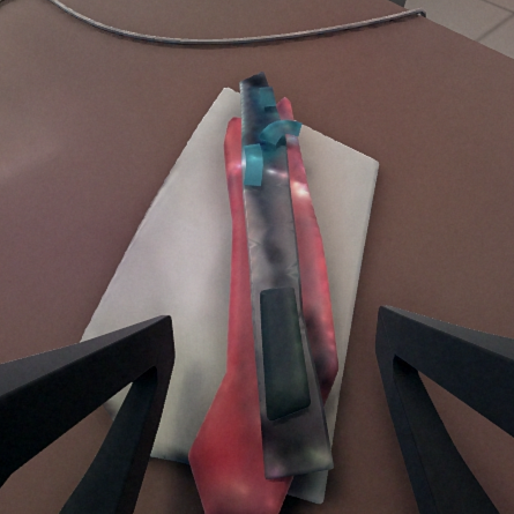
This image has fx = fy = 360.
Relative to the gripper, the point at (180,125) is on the left.
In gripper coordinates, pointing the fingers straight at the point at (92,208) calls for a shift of 76 millimeters to the left and 20 millimeters up.
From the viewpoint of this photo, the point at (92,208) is 151 millimeters away.
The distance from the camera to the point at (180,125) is 178 millimeters.
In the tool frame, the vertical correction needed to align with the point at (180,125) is 53 millimeters up.
